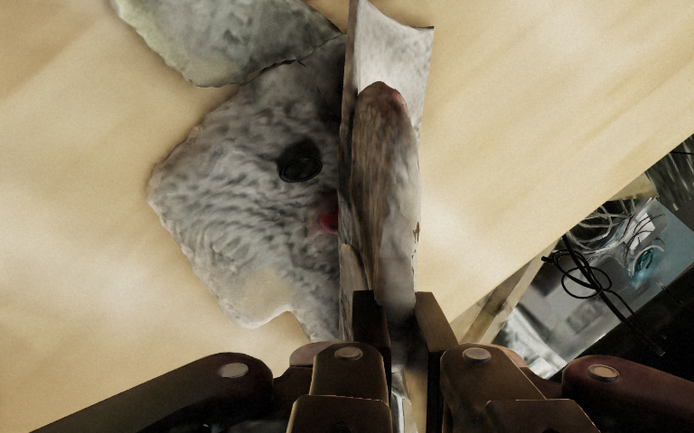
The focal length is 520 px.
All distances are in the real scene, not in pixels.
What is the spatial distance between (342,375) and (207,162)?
0.423ft

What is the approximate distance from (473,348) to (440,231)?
0.174 m

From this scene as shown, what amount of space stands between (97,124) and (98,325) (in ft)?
0.288

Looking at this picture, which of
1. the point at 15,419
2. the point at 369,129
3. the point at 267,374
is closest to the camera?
the point at 267,374

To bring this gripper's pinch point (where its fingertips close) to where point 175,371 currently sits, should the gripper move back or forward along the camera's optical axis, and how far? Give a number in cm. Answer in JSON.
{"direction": "back", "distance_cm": 5.3}

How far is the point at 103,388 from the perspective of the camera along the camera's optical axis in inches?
9.14

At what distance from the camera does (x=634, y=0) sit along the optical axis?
229mm

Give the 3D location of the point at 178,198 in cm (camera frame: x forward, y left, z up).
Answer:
(19.1, 6.2, 0.7)

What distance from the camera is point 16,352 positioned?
8.10 inches

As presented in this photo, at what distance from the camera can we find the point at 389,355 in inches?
3.74

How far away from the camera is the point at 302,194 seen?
8.21 inches

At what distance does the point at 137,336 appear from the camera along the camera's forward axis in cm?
22.4

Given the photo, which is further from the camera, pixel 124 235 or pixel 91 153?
pixel 124 235

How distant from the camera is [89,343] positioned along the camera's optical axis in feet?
0.711

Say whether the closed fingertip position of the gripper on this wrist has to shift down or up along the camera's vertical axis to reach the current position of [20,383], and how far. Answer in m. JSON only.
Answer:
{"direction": "down", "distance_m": 0.041}

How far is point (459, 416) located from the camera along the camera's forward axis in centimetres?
7.4

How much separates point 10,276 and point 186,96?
92 mm

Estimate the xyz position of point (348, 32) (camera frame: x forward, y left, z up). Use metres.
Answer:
(0.152, 0.000, 0.054)

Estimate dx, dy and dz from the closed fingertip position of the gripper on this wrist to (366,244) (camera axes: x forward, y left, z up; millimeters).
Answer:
(17, 5, 20)

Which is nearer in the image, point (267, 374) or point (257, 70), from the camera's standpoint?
point (267, 374)

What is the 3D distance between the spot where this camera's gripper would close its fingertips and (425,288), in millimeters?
150

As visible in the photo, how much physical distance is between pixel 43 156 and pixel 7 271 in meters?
0.048

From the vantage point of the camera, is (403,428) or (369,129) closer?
(369,129)

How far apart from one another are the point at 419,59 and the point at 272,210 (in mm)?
80

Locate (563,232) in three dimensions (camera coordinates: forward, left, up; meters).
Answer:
(0.299, -0.124, -0.009)

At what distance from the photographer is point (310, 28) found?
0.583 feet

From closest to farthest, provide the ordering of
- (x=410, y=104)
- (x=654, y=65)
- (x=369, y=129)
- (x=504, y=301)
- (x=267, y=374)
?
(x=267, y=374)
(x=369, y=129)
(x=410, y=104)
(x=654, y=65)
(x=504, y=301)
